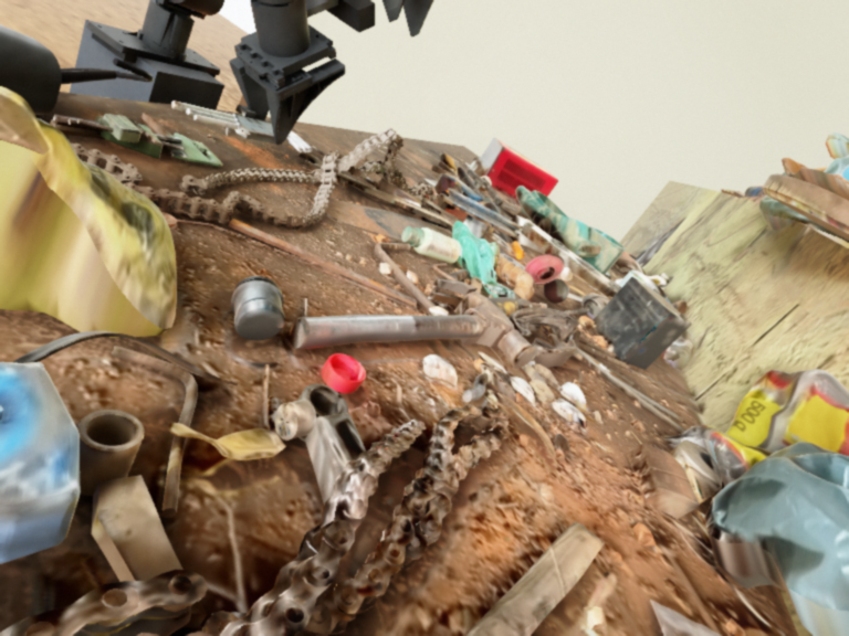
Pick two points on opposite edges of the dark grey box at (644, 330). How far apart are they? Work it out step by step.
Actual size ~ 11.3 cm
Edges: (611, 299), (665, 349)
Apparent size = sqrt((665 - 611)**2 + (349 - 299)**2) = 74 px
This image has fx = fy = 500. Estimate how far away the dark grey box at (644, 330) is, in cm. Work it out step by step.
Distance from the camera = focal length * actual size / apparent size = 500 * 11.3 / 74 = 76.4 cm
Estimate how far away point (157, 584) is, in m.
0.17
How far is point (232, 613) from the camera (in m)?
0.18
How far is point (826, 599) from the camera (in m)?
0.32
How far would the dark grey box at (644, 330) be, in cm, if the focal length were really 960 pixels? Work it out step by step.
Distance from the camera = focal length * actual size / apparent size = 960 * 11.3 / 74 = 146.6 cm
